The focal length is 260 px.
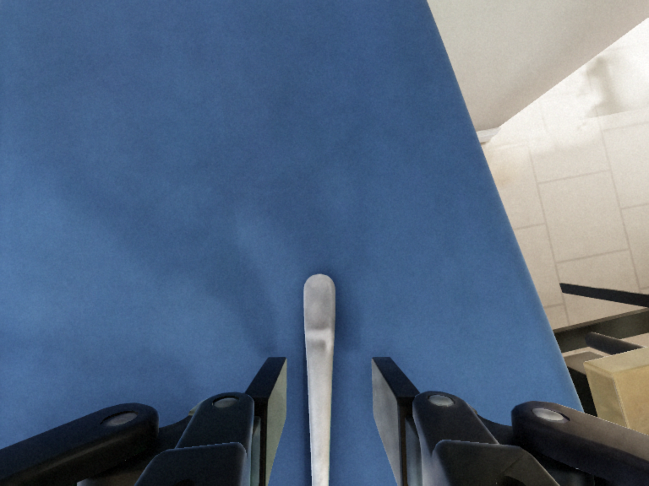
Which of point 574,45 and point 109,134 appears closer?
point 109,134

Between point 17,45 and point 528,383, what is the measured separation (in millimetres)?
282

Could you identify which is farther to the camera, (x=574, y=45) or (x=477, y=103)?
(x=477, y=103)

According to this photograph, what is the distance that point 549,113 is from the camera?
1048 millimetres

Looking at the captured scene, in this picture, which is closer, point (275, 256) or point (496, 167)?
point (275, 256)

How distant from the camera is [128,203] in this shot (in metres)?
0.12

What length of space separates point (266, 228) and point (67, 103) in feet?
0.35

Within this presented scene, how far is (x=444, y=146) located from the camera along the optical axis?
4.97 inches

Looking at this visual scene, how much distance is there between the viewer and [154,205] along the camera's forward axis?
0.387 ft

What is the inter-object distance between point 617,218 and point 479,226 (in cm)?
140.5

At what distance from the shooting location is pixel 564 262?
1022mm

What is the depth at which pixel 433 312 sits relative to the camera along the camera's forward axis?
0.400 feet

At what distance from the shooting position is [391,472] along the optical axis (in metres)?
0.12

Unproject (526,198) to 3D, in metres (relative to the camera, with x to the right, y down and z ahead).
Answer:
(0.792, -0.174, 1.034)

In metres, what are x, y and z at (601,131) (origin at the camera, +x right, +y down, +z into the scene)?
(1.100, -0.445, 1.045)

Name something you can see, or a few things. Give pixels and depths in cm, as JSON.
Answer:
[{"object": "silver spoon", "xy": [319, 409], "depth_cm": 10.9}]

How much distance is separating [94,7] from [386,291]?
0.615 feet

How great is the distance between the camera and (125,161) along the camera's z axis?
4.65 inches
